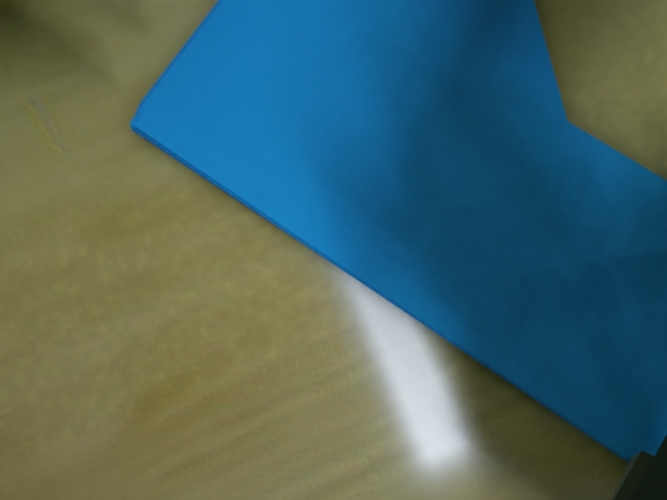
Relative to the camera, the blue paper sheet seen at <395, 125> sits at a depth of 15 centimeters.
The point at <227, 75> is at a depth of 16 centimeters.
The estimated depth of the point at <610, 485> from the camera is 14 centimeters.
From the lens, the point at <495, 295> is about 15 centimeters away.
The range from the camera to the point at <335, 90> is 16 centimeters.
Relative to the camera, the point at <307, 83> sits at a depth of 16 centimeters.
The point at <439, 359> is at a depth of 15 centimeters.
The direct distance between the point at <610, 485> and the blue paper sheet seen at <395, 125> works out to 13 centimeters.
